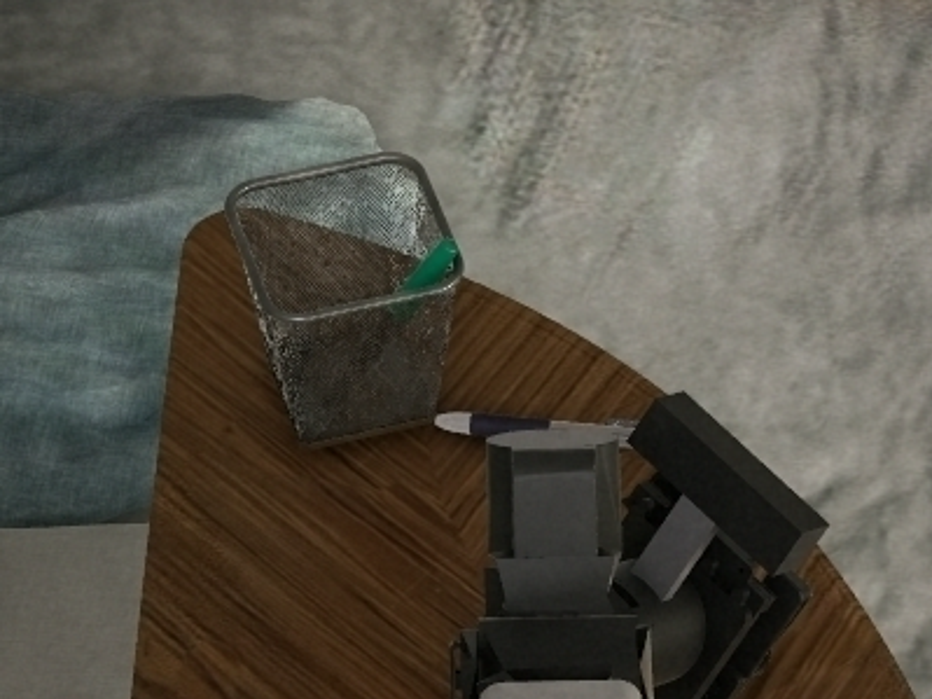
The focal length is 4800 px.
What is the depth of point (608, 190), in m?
3.155
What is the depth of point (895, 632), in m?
2.873
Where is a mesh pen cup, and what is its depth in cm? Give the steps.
Position in the image: (297, 377)
Endpoints: (323, 164), (400, 430)
Span in the image = √((400 - 323)² + (430 - 164)²) = 277 px
Actual span ≈ 13.8 cm
Distance = focal length · actual span / span in the image = 4800 · 13.8 / 277 = 239.1 cm
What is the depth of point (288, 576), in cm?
228.1
